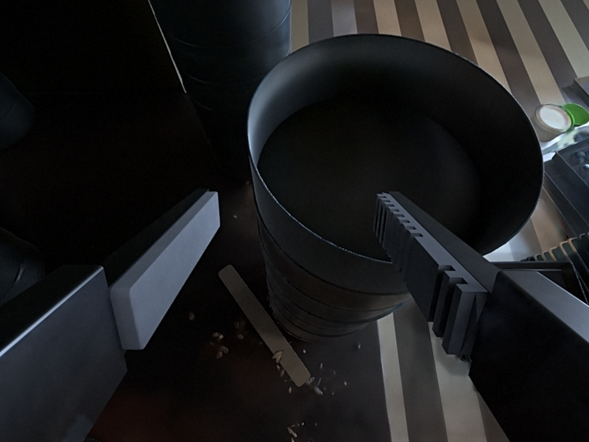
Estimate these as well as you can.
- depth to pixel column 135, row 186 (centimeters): 60
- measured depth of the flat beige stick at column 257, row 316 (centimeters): 51
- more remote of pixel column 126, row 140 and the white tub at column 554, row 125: white tub at column 554, row 125
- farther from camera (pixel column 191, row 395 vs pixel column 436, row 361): pixel column 436, row 361
